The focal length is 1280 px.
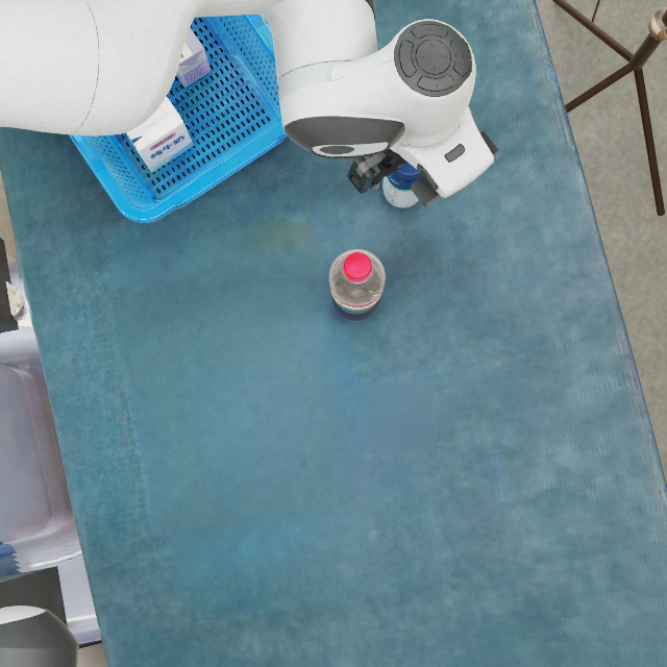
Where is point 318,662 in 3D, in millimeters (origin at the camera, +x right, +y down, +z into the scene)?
(-18, 396, 1540)

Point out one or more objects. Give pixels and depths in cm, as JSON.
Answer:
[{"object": "soda bottle", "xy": [351, 296], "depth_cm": 140.3}, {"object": "blue basket", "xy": [273, 133], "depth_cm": 150.6}]

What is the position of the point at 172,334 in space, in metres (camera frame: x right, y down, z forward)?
(-0.200, 0.001, 1.588)

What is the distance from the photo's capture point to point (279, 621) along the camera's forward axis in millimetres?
1546

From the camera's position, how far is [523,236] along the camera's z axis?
1598 millimetres

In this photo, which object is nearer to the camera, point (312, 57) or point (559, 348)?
point (312, 57)

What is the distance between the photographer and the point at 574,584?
1.548 meters

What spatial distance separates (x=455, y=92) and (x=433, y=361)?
52.8cm

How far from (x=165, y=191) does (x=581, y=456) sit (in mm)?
612

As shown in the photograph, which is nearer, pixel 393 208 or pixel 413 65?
pixel 413 65

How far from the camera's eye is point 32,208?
1.607 m

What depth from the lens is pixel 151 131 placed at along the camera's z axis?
1.504 metres

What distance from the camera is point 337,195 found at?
1606 millimetres

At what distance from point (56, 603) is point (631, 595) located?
0.820 metres

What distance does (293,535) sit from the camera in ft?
5.111

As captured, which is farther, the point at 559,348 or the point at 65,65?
the point at 559,348

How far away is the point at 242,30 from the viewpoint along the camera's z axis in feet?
5.135

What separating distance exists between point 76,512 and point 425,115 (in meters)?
0.713
